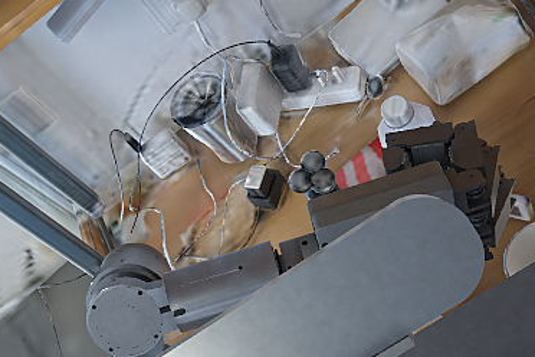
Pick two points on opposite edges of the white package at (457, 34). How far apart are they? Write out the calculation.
Actual size ≈ 9.9 cm
Edges: (440, 10), (487, 74)
Size in pixels = √((487 − 440)² + (74 − 10)²) = 79 px
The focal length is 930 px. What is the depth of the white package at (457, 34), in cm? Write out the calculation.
Depth = focal length × actual size / size in pixels = 930 × 9.9 / 79 = 116.5 cm
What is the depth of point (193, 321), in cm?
71.8
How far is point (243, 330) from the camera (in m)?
0.352
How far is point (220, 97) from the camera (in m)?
1.198
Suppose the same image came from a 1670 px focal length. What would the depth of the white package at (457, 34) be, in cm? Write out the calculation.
Depth = focal length × actual size / size in pixels = 1670 × 9.9 / 79 = 209.3 cm
